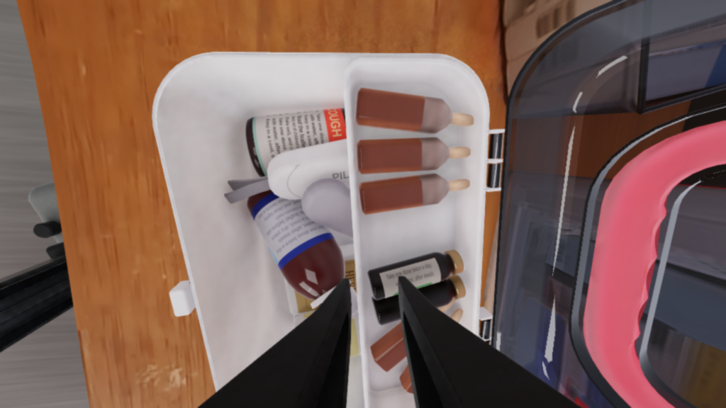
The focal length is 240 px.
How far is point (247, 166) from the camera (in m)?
0.190
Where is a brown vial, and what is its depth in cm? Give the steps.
Pixel: (381, 157)
Endpoints: (412, 138), (413, 171)
Size in the image = √((413 - 412)² + (171 - 138)²) = 33 px
Actual size ≈ 1.7 cm
Depth = focal length · actual size / size in the image = 240 · 1.7 / 33 = 12.4 cm
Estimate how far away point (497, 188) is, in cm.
13.1
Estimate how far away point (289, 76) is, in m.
0.121
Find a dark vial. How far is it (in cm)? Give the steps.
Pixel: (451, 262)
Endpoints: (369, 286), (464, 259)
Size in the image = √((464 - 369)² + (286 - 259)²) = 99 px
Actual size ≈ 5.7 cm
Depth = focal length · actual size / size in the image = 240 · 5.7 / 99 = 13.8 cm
